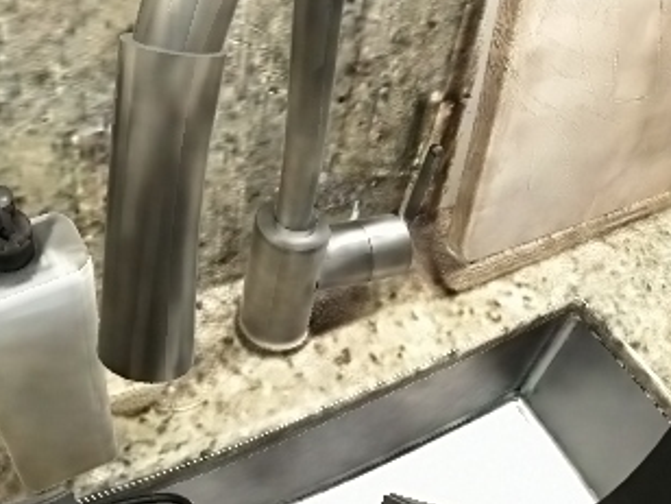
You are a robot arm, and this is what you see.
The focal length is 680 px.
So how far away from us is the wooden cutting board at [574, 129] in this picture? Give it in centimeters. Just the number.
52.5

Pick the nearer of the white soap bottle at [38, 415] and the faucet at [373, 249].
white soap bottle

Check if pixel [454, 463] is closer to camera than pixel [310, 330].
No

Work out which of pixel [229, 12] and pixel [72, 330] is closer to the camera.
pixel [229, 12]

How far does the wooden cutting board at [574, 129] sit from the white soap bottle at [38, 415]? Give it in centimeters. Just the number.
44.5

